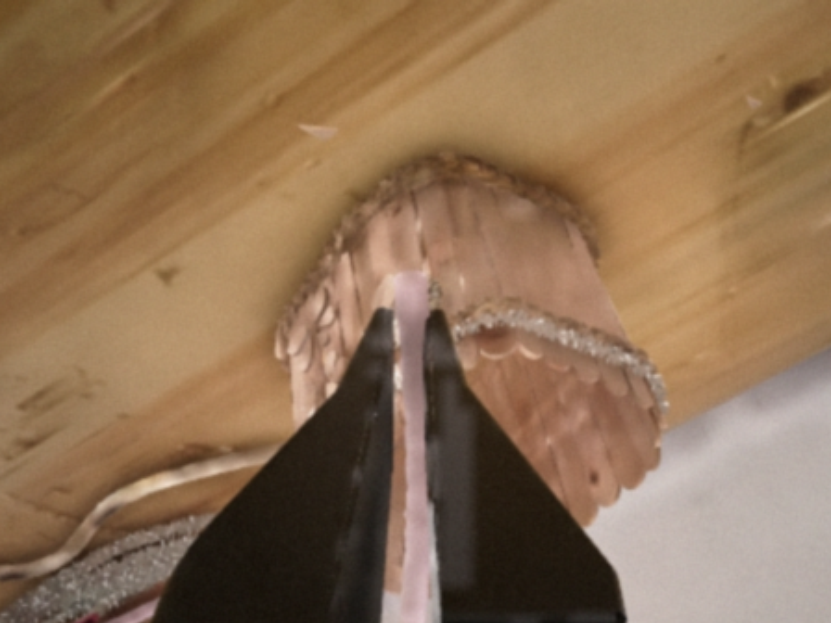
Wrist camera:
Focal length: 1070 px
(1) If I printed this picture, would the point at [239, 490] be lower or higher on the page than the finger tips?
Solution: lower
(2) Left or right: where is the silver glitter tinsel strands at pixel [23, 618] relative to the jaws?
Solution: left
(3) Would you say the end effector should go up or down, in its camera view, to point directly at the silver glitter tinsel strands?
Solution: down
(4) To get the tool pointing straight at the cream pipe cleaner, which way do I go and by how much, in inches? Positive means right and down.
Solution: [-6.8, 7.8]
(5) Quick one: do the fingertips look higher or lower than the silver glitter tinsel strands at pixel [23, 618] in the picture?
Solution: higher
